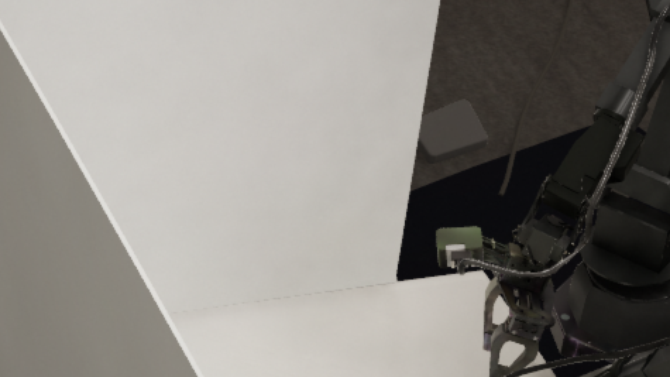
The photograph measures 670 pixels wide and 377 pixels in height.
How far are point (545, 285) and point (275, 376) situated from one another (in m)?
0.44

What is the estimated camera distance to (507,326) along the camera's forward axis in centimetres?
379.6

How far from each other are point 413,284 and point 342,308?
10.8 cm

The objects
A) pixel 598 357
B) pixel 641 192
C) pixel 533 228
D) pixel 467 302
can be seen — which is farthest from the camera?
pixel 467 302

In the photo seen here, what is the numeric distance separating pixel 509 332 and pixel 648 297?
12.30 inches

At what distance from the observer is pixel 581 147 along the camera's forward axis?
3784 millimetres

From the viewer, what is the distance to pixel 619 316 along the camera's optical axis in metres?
4.03

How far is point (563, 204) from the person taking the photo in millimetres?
3768

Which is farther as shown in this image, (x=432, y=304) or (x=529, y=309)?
(x=432, y=304)

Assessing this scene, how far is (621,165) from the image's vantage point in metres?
3.77

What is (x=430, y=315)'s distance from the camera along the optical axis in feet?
13.92

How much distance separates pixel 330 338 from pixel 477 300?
0.21m

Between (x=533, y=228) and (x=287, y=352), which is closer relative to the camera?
(x=533, y=228)

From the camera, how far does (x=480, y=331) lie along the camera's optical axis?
423.2 cm

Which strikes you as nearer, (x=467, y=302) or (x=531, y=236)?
(x=531, y=236)

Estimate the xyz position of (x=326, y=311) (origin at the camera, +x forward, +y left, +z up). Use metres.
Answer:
(4.223, 0.010, -0.147)

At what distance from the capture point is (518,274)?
3.73 m

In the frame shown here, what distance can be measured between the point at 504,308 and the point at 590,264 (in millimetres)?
260

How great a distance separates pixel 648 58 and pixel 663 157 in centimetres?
19.5

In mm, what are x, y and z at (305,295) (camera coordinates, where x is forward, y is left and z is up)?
(4242, 36, -129)

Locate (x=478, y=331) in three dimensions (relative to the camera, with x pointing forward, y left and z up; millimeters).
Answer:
(4232, -173, -171)

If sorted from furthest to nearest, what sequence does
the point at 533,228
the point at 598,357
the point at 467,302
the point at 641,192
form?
1. the point at 467,302
2. the point at 641,192
3. the point at 533,228
4. the point at 598,357

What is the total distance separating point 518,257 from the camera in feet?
12.47
